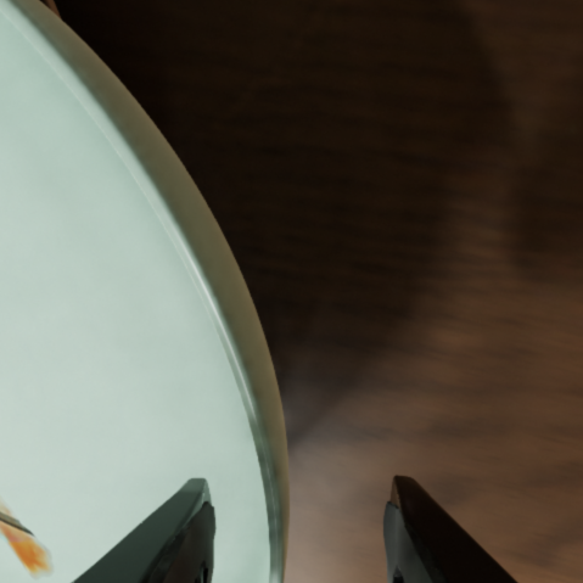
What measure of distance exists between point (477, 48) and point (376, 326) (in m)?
0.059

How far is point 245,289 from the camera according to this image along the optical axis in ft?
0.282

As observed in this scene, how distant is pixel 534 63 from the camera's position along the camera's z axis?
103mm

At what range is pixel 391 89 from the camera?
110 millimetres

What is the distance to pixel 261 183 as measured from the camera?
12.3cm

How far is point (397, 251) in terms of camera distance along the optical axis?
0.123m

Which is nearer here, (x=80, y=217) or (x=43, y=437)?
(x=80, y=217)

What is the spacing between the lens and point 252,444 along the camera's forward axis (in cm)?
10.4

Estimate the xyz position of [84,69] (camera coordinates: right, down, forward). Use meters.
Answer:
(-0.024, -0.026, 0.070)

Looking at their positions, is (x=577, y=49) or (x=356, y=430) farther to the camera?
(x=356, y=430)

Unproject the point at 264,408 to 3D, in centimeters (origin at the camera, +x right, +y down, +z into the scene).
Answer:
(-0.4, 1.5, 7.7)

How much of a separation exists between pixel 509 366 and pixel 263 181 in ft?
0.219

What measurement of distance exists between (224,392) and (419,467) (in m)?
0.066

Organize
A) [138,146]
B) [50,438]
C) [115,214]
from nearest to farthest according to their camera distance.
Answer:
[138,146], [115,214], [50,438]

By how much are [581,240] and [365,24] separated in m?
0.058

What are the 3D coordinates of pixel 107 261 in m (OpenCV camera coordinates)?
(-0.032, -0.005, 0.103)

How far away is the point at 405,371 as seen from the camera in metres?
0.134

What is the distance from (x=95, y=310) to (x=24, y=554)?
8.4 cm

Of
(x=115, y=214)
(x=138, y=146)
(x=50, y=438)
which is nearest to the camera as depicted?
(x=138, y=146)

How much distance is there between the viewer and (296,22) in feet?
0.359

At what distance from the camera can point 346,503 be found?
0.154 metres

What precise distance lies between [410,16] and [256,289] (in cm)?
6.3

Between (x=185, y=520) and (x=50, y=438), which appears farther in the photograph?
(x=50, y=438)
